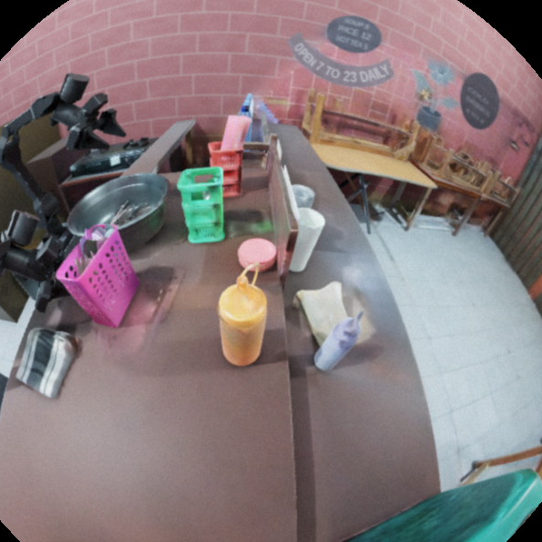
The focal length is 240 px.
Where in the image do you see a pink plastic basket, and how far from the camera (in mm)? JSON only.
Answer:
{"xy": [111, 290], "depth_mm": 383}

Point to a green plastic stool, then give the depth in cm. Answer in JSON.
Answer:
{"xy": [382, 536], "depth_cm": 17.4}

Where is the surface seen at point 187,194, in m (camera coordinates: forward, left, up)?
(0.493, 0.182, 0.171)

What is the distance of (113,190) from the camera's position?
2.070ft

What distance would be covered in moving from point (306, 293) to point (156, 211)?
0.41 m

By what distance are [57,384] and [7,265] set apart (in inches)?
10.66

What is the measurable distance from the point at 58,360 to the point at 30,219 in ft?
0.97

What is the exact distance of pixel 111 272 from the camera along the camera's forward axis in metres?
0.38

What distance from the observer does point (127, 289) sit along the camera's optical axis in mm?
442

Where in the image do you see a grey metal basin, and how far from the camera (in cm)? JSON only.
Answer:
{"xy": [133, 187], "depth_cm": 65.5}

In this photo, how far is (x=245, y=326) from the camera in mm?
287

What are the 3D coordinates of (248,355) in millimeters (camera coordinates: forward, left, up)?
(352, 35, -129)

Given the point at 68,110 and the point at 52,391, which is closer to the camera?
the point at 52,391

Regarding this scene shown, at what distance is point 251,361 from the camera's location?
0.38 metres

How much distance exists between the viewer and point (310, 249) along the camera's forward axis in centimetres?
57.2

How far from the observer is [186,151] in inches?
73.69

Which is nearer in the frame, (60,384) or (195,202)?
(60,384)

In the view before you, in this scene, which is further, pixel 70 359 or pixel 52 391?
pixel 70 359

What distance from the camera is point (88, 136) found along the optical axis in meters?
0.37

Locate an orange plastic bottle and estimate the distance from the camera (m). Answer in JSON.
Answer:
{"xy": [244, 350], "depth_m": 0.335}

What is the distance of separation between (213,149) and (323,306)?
0.59 meters
